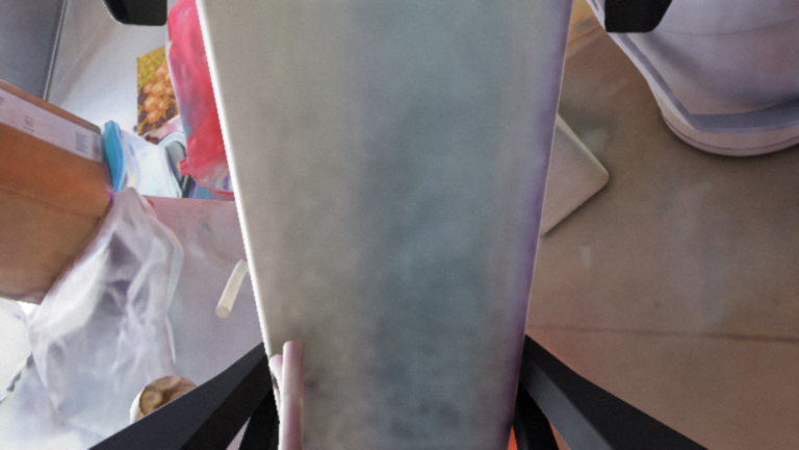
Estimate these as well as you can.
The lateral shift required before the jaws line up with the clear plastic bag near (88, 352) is 289 millimetres to the left.
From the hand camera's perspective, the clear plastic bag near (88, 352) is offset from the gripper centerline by 208 millimetres down.
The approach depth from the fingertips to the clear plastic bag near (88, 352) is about 222 millimetres.
